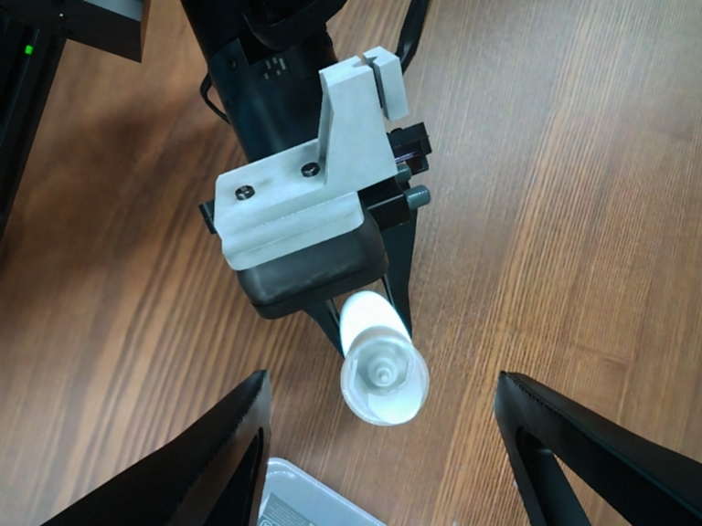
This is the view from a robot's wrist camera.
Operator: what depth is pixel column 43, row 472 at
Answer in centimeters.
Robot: Around 27.2 cm.
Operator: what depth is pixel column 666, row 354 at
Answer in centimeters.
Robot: Around 26.6 cm.
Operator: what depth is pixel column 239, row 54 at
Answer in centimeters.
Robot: Around 15.2 cm.
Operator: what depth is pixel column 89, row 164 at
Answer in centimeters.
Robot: Around 27.9 cm.
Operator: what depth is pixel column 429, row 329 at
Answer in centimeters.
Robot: Around 27.0 cm.
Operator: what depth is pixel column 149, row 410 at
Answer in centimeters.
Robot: Around 27.2 cm.
